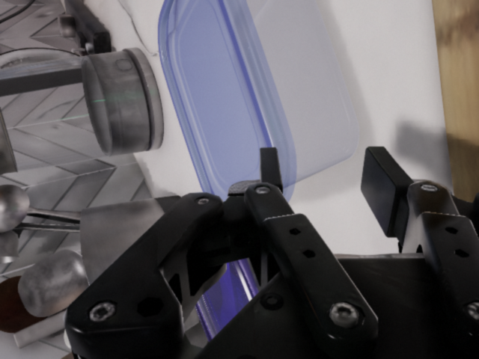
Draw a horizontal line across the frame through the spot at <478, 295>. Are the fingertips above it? Yes
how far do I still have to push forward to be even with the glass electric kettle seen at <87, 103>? 33.3 centimetres
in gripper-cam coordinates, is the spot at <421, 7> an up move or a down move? Up
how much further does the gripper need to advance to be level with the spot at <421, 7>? 5.2 centimetres
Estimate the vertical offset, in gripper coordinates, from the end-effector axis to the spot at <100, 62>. Down 2.4 centimetres
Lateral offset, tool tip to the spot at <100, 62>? Left 23.1 centimetres
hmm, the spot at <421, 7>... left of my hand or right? Right
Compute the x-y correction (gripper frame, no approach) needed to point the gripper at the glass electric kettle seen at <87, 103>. Left 23.8 centimetres, down 6.7 centimetres
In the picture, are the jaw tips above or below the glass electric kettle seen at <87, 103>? Below
